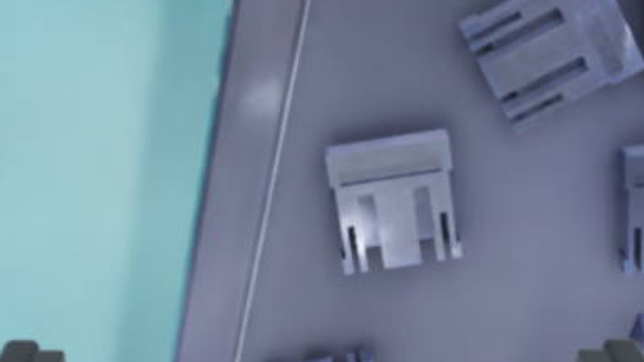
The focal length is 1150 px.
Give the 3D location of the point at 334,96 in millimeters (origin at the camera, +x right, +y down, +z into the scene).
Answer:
(2, -13, 172)

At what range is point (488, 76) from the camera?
0.167 meters

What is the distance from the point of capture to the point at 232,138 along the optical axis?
0.162 metres

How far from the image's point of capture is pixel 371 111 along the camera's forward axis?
0.174 metres

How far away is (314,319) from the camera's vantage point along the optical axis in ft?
0.621

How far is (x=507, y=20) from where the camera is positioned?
0.165m

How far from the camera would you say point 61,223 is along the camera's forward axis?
0.194 metres

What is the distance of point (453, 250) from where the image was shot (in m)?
0.180

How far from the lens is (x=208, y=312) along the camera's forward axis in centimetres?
17.4

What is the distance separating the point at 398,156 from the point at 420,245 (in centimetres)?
1.9

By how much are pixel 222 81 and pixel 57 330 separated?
6.9 centimetres

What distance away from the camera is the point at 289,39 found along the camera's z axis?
15.6 cm

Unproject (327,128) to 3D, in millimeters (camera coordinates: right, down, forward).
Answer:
(1, -8, 174)

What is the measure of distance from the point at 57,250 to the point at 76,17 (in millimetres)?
42

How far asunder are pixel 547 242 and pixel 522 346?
20mm

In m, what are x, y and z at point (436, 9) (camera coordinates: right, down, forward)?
(0.017, -0.025, 0.167)
